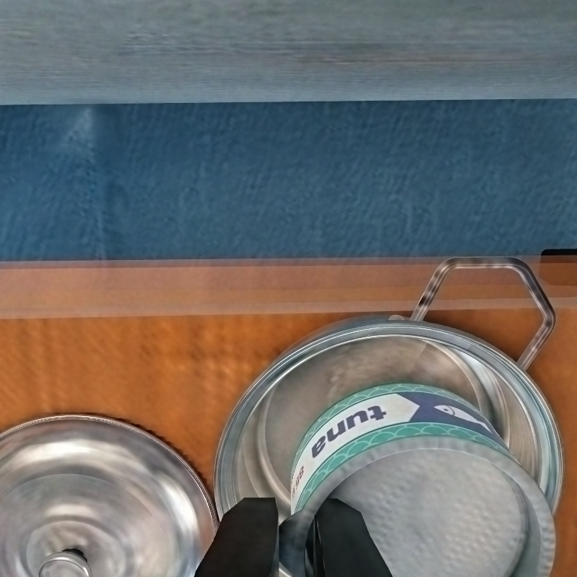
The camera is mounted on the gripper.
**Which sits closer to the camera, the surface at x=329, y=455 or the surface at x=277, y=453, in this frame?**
The surface at x=329, y=455.

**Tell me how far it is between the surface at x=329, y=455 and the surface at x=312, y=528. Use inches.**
Roughly 0.8 inches.

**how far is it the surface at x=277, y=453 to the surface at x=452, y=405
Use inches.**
Roughly 2.7 inches.

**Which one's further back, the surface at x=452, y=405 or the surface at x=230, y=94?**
The surface at x=230, y=94.

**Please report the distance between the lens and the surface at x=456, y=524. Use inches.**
Roughly 5.6 inches.

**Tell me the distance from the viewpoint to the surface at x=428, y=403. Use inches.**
Roughly 5.7 inches.

